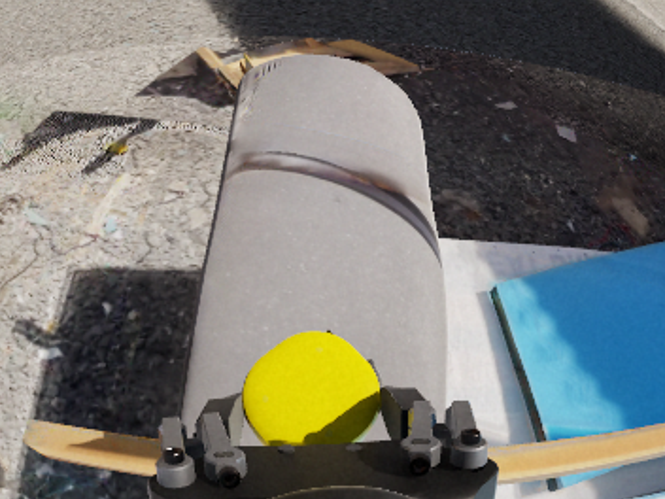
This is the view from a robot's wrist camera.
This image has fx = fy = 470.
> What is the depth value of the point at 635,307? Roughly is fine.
80 cm
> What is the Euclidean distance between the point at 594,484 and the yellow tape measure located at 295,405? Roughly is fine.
76 cm
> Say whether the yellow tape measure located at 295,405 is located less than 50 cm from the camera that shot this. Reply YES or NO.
YES
